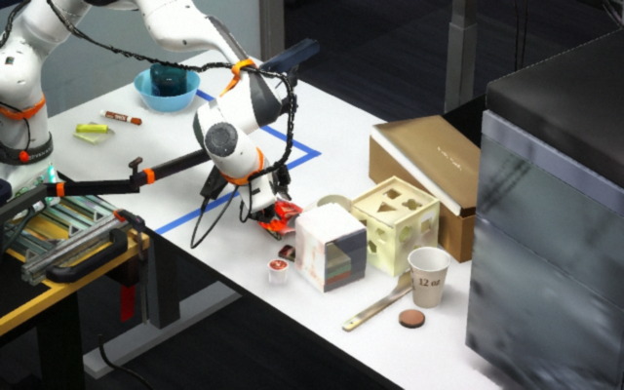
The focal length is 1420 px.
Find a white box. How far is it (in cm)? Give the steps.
Position in the image: (351, 257)
Endpoints: (331, 202), (331, 291)
Size in the image = 291 - 202 = 89 px
True size ≈ 19.7 cm
Depth = focal length × true size / size in the image = 1420 × 19.7 / 89 = 314.3 cm
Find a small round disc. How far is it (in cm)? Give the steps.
Position in the image: (414, 322)
Endpoints: (399, 318), (424, 318)
Size in the image = 424 - 399 = 25 px
True size ≈ 5.4 cm
Depth = focal length × true size / size in the image = 1420 × 5.4 / 25 = 306.7 cm
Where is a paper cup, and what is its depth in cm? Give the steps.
Position in the image: (431, 263)
Endpoints: (416, 306), (432, 247)
Size in the image = √((432 - 416)² + (306 - 247)²) = 61 px
True size ≈ 12.9 cm
Depth = focal length × true size / size in the image = 1420 × 12.9 / 61 = 300.3 cm
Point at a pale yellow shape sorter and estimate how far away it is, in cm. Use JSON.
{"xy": [368, 209], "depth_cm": 312.4}
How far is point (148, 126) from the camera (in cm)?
369.4
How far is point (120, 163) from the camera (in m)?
3.538
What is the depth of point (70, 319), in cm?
354.6
